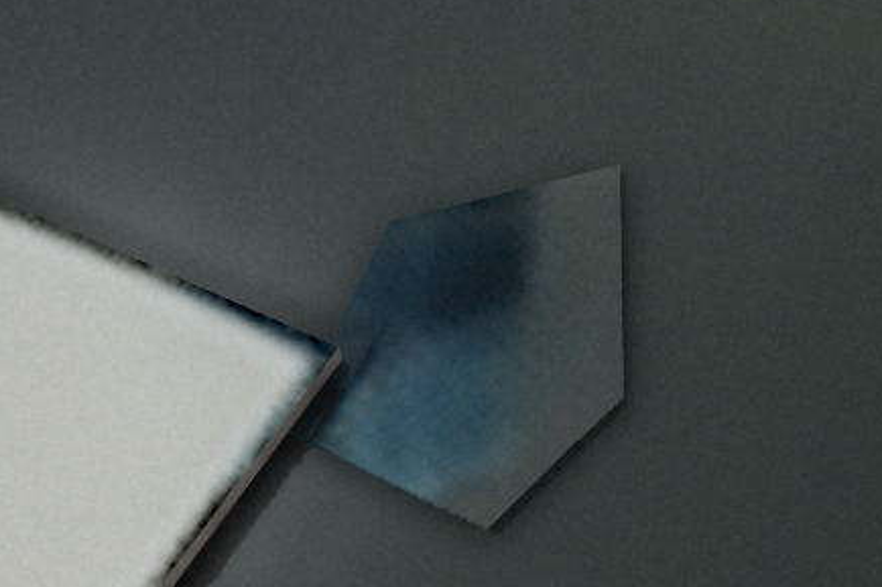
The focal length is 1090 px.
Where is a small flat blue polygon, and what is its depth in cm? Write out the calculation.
Location: (480, 417)
Endpoints: (372, 258), (623, 384)
Size in pixels = sqrt((623 - 372)^2 + (384 - 258)^2) = 281 px
Physical size ≈ 7.4 cm
Distance from the camera = focal length * physical size / size in pixels = 1090 * 7.4 / 281 = 28.7 cm
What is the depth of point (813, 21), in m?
0.324
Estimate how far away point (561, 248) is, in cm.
28.8
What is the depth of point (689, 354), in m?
0.278
